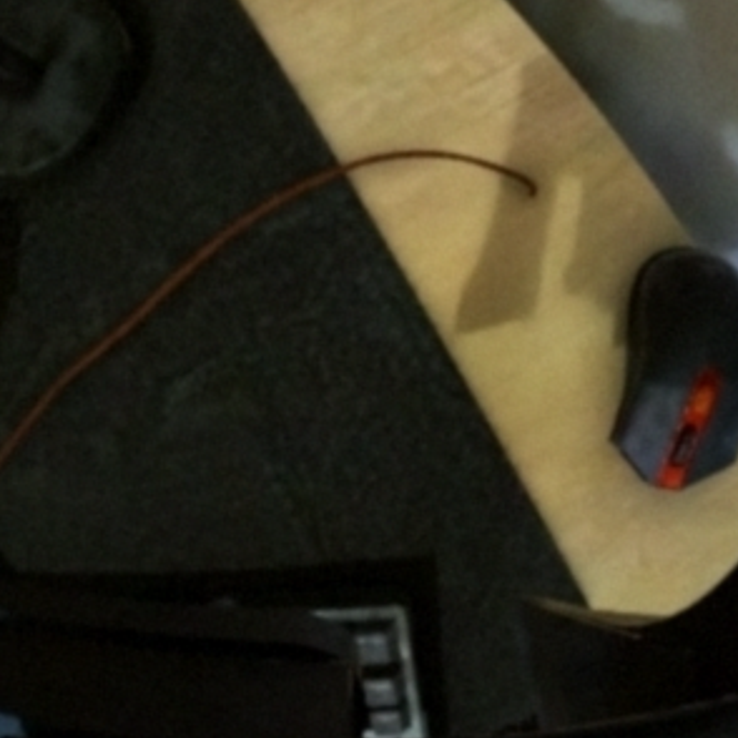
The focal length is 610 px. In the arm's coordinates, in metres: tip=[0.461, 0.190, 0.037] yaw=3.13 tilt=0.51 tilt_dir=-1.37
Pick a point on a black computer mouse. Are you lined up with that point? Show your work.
Black computer mouse: pixel (694, 392)
Spot straight below the gripper: (407, 513)
Offset right in the image ≈ 0.126 m
Offset up in the image ≈ 0.054 m
Image right, in the arm's axes = (cos(yaw), sin(yaw)) = (cos(3.13), sin(3.13)) = (-1.000, 0.012)
Image up, in the arm's axes = (-sin(yaw), cos(yaw)) = (-0.012, -1.000)
Move = offset right * image right + offset up * image up = 0.126 * (-1.000, 0.012) + 0.054 * (-0.012, -1.000) = (-0.127, -0.052) m
Goal = tip + move = (0.461, 0.190) + (-0.127, -0.052) = (0.334, 0.138) m
Distance to move = sqrt((-0.127)^2 + (-0.052)^2) = 0.137 m
Lined up (within 0.02 m)? 0.137 >= 0.02, so no
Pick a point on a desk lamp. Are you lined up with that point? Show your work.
Desk lamp: pixel (38, 114)
Spot straight below the gripper: (407, 513)
Offset right in the image ≈ -0.200 m
Offset up in the image ≈ 0.211 m
Image right, in the arm's axes = (cos(yaw), sin(yaw)) = (cos(3.13), sin(3.13)) = (-1.000, 0.012)
Image up, in the arm's axes = (-sin(yaw), cos(yaw)) = (-0.012, -1.000)
Move = offset right * image right + offset up * image up = -0.200 * (-1.000, 0.012) + 0.211 * (-0.012, -1.000) = (0.197, -0.213) m
Goal = tip + move = (0.461, 0.190) + (0.197, -0.213) = (0.658, -0.023) m
Distance to move = sqrt(0.197^2 + (-0.213)^2) = 0.290 m
Lined up (within 0.02 m)? 0.290 >= 0.02, so no
